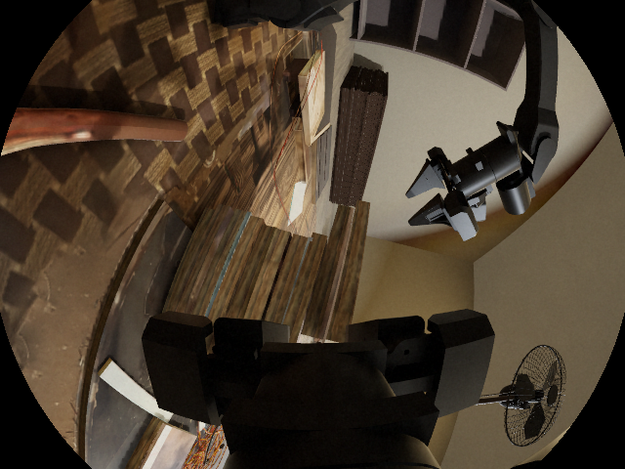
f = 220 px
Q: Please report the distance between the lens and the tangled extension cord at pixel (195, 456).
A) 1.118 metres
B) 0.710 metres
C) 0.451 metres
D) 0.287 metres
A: D
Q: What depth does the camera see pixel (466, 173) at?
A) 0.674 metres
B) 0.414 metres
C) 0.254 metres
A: C
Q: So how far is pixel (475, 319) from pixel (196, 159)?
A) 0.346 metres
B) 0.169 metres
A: A
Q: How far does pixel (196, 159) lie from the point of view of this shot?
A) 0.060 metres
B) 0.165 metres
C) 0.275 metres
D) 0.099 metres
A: C
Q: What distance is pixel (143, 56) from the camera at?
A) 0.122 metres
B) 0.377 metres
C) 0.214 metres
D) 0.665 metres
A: A
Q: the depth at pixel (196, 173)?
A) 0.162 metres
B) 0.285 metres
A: B
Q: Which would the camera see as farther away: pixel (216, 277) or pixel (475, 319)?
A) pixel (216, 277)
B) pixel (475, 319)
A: A
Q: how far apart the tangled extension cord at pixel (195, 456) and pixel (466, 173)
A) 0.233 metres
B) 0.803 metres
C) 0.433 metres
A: B
